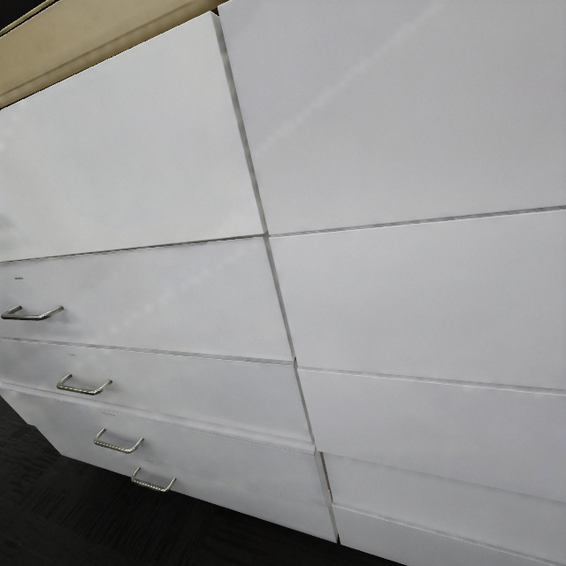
Question: Which one's further back, point (538,233) or the counter drawer at (383,292)?
Answer: It's the counter drawer at (383,292).

Question: Which one's further back, point (438,354) or point (149,280)?
Answer: It's point (149,280).

Question: Which one's further back, point (295,148) or point (447,485)?
Answer: It's point (447,485).

